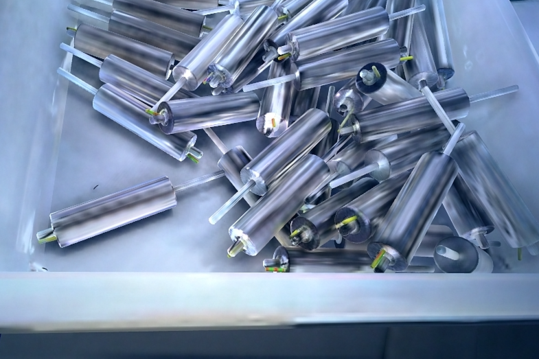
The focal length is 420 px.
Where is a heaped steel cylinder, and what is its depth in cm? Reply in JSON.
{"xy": [257, 182], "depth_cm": 17.6}
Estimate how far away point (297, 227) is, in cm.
17.0
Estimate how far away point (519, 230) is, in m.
0.173
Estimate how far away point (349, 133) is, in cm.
19.6
